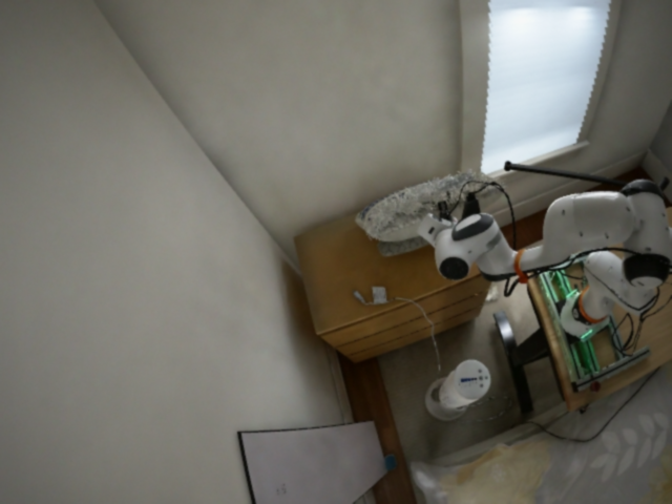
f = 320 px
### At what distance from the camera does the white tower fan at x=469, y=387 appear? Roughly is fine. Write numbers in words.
Seventy-eight centimetres.

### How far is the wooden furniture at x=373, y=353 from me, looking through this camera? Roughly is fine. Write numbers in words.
One hundred seventy-one centimetres.

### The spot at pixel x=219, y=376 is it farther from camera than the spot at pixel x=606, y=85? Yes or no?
No.

